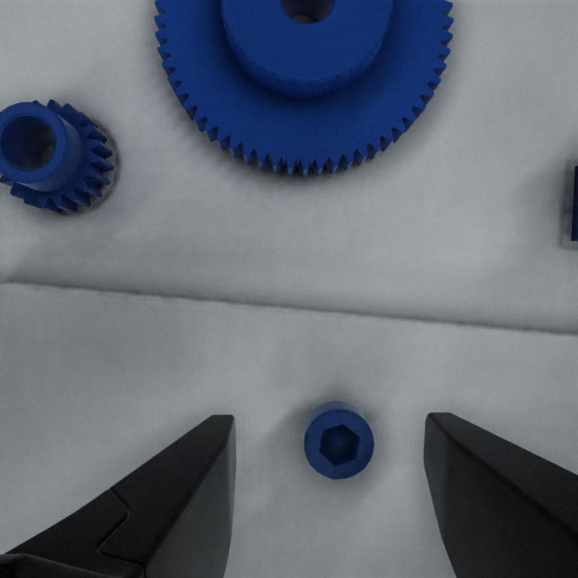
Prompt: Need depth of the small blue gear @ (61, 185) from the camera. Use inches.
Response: It's about 5.0 inches away.

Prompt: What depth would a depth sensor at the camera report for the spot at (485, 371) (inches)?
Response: Somewhere near 5.0 inches.

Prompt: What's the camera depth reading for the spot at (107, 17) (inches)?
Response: 5.5 inches from the camera.

